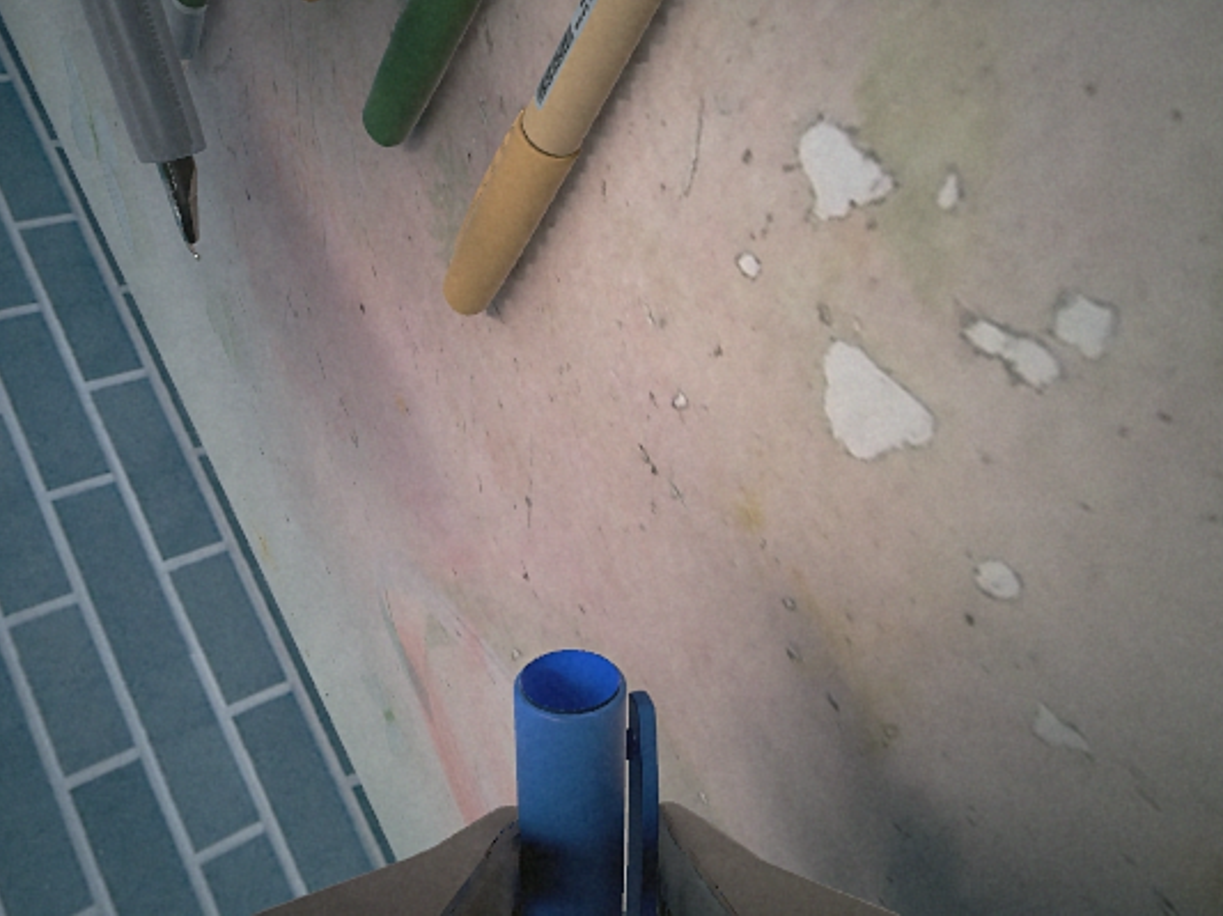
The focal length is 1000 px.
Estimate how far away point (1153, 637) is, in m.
0.128
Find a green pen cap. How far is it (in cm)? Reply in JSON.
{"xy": [409, 86], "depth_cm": 22.1}
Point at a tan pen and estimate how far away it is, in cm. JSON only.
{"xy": [549, 113], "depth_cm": 17.9}
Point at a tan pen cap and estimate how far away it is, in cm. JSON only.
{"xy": [512, 173], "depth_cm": 19.3}
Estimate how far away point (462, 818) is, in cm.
40.2
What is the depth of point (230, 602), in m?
0.573
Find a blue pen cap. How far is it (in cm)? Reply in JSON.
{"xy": [588, 859], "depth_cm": 11.9}
